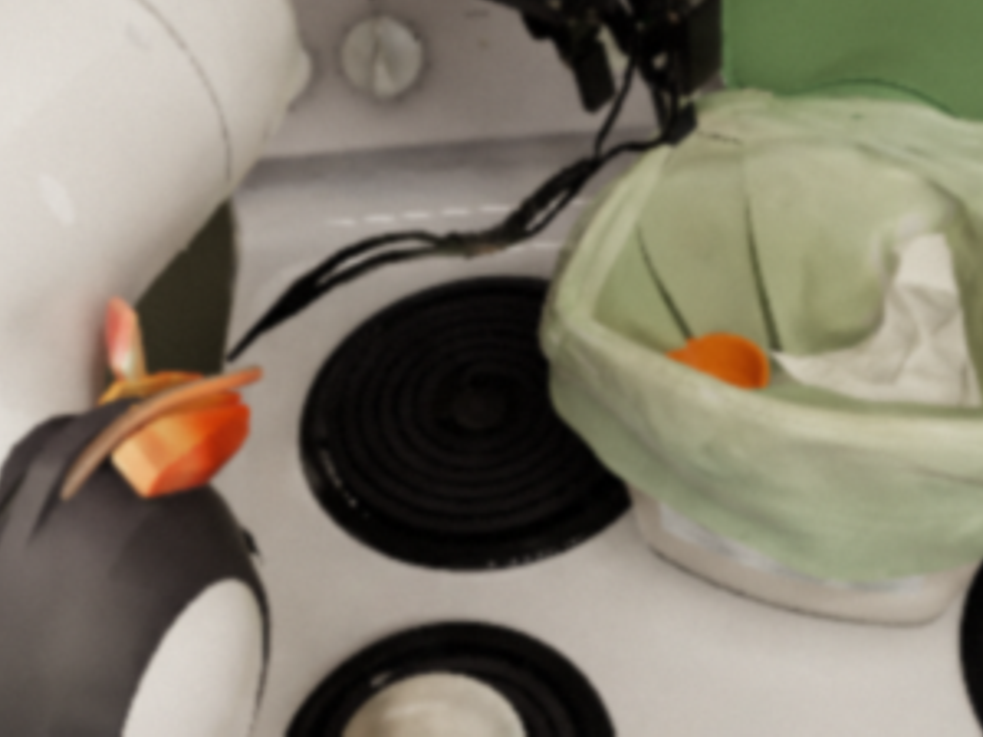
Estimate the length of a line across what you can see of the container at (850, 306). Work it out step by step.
Actual size ≈ 25.7 cm
Edge pixels: (734, 539), (946, 115)
Size in pixels = √((946 − 734)² + (539 − 115)²) = 474 px
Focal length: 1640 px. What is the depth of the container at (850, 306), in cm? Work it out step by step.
Depth = focal length × actual size ÷ size in pixels = 1640 × 25.7 ÷ 474 = 88.9 cm
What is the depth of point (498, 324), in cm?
112.7
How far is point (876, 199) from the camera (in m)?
0.928
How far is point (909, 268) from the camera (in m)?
0.903
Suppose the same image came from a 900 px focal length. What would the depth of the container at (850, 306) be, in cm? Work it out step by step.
Depth = focal length × actual size ÷ size in pixels = 900 × 25.7 ÷ 474 = 48.8 cm
